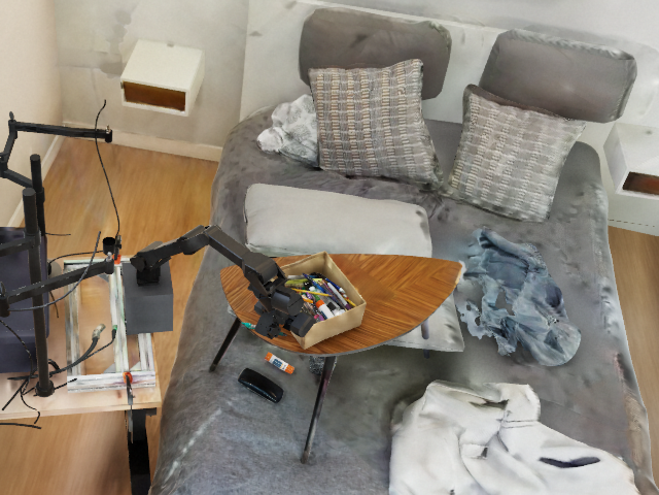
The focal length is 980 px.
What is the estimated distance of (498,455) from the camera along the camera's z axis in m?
3.12

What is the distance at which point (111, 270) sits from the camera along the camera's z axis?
2.30 m

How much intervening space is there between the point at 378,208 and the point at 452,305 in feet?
1.48

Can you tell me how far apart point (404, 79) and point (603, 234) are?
3.508 ft

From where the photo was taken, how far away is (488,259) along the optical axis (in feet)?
12.51

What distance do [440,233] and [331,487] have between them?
1.24 metres

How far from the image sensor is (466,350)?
3485 millimetres

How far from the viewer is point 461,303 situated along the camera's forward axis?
11.929ft

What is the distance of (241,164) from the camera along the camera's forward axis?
402.2cm

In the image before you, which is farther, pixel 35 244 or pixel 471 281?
pixel 471 281

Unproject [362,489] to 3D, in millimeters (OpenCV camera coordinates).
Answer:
(104, 750, 3055)

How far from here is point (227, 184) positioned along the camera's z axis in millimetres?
3975

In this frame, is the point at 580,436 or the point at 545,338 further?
the point at 545,338

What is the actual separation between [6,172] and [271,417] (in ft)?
3.69

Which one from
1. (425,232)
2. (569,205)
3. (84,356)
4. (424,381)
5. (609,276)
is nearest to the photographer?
(84,356)

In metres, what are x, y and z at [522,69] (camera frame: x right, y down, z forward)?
(0.794, -0.730, 4.044)

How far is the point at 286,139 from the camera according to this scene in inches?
160.09

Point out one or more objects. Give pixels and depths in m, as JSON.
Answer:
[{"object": "patterned pillow", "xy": [361, 127], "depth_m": 3.887}, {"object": "black case", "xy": [250, 385], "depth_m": 3.227}, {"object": "blue grey cloth", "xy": [540, 335], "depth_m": 3.530}]
